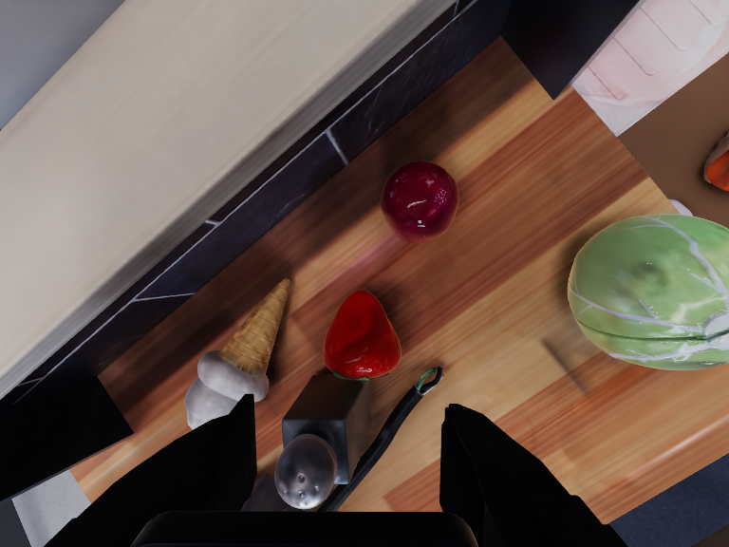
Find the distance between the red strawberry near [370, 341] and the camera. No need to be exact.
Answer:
15 centimeters.
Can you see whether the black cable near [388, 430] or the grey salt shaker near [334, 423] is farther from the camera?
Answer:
The black cable.
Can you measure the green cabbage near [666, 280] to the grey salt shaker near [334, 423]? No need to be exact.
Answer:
14 centimeters.
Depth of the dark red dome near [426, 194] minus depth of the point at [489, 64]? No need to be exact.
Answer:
-3 centimeters.
